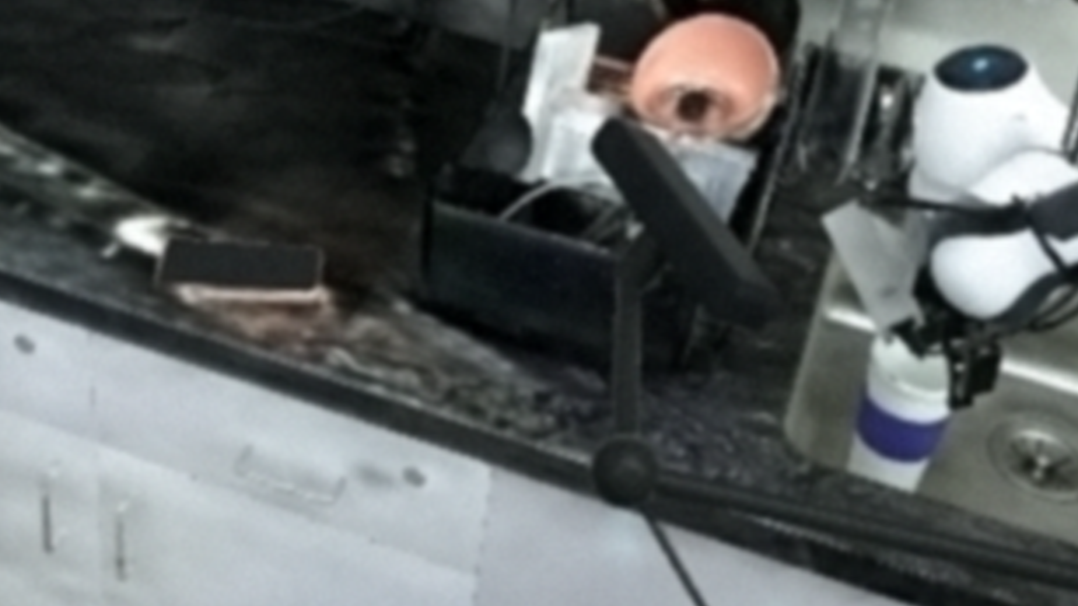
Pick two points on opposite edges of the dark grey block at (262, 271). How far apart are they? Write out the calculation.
Actual size ≈ 15.0 cm
Edge pixels: (158, 264), (321, 275)
Size in pixels = sqrt((321 - 158)^2 + (275 - 264)^2) = 163 px
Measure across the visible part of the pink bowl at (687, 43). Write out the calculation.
Actual size ≈ 13.4 cm
Edge pixels: (644, 50), (773, 89)
Size in pixels = sqrt((773 - 644)^2 + (89 - 50)^2) = 135 px
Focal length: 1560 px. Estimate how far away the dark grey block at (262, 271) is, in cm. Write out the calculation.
Distance = focal length * actual size / size in pixels = 1560 * 15.0 / 163 = 143.6 cm
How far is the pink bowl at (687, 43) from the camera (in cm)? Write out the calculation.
Distance = focal length * actual size / size in pixels = 1560 * 13.4 / 135 = 154.8 cm
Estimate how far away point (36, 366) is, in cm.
150.0
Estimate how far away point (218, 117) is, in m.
1.669
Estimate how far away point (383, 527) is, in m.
1.455
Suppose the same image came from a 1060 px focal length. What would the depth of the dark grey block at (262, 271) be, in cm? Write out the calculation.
Distance = focal length * actual size / size in pixels = 1060 * 15.0 / 163 = 97.5 cm
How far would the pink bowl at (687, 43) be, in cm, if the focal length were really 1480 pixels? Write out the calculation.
Distance = focal length * actual size / size in pixels = 1480 * 13.4 / 135 = 146.9 cm
